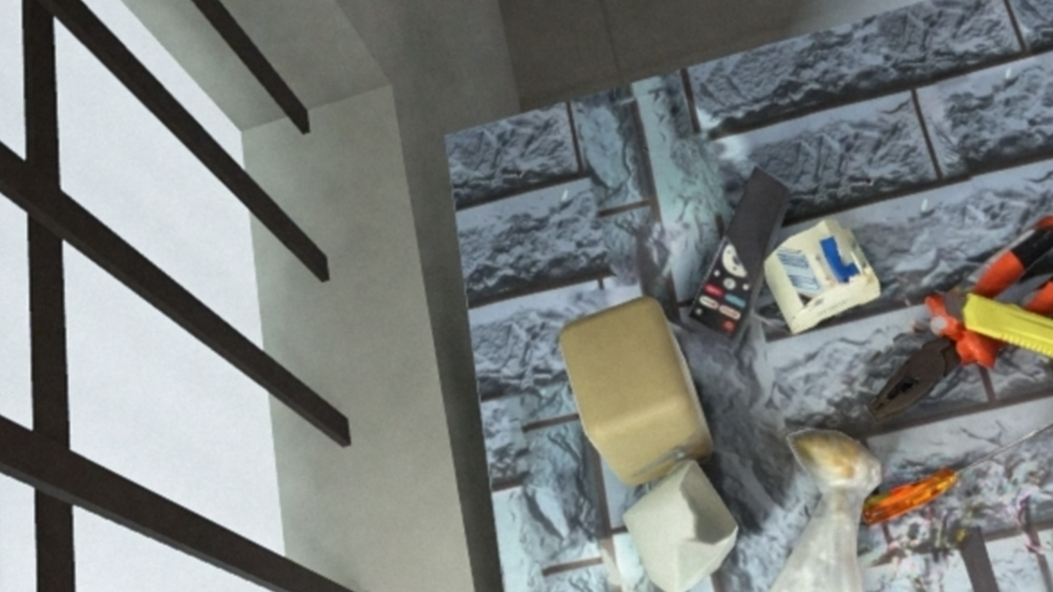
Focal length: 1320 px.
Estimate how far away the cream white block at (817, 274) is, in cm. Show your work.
True span: about 7.2 cm
Edges: (774, 296), (862, 252)
Span in the image = sqrt((862 - 774)^2 + (296 - 252)^2) = 98 px
Distance from the camera = focal length * true span / span in the image = 1320 * 7.2 / 98 = 97.0 cm
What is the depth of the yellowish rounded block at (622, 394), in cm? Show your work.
True span: about 8.0 cm
Edges: (577, 410), (688, 373)
Span in the image = sqrt((688 - 577)^2 + (410 - 373)^2) = 117 px
Distance from the camera = focal length * true span / span in the image = 1320 * 8.0 / 117 = 90.3 cm
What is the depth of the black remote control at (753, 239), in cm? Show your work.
True span: about 13.3 cm
Edges: (710, 336), (779, 181)
Span in the image = sqrt((779 - 710)^2 + (336 - 181)^2) = 170 px
Distance from the camera = focal length * true span / span in the image = 1320 * 13.3 / 170 = 103.3 cm
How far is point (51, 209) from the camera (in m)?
0.73
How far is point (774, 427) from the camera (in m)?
0.97
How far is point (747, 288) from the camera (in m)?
0.99
